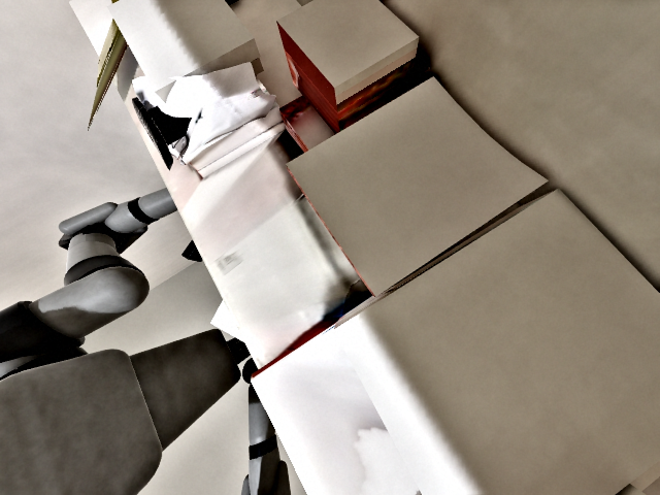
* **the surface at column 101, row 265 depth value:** 316 millimetres
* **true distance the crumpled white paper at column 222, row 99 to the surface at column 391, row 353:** 391 millimetres
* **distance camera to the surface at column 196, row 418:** 380 millimetres
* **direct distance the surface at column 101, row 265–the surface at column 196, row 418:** 336 millimetres
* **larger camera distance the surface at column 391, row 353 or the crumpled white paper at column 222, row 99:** The crumpled white paper at column 222, row 99
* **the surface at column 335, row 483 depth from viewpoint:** 223 millimetres
